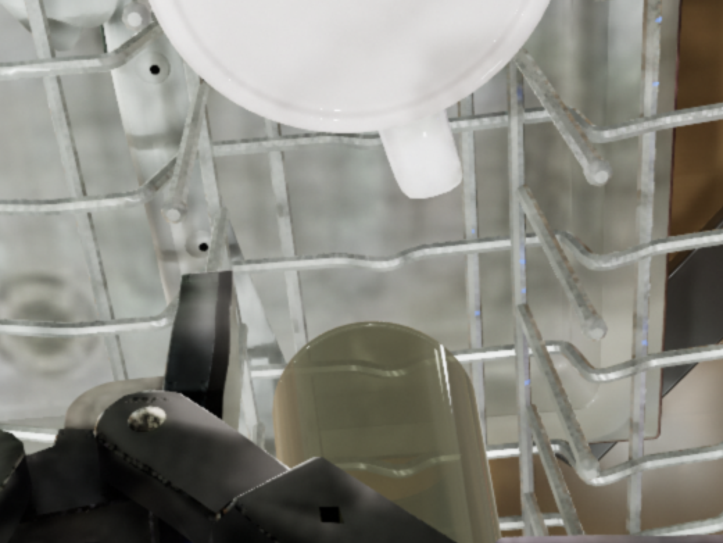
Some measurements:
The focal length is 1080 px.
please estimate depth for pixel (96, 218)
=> 76.1 cm.
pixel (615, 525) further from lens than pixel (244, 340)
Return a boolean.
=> True
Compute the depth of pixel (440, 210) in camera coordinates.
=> Pixel (440, 210) sits about 76.9 cm away.
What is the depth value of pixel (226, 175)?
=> The camera is 75.2 cm from pixel (226, 175).
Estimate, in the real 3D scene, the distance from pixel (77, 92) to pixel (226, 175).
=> It comes to 11.6 cm.
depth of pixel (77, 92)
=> Maybe 72.3 cm.
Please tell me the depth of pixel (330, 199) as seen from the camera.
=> It's about 76.2 cm away.
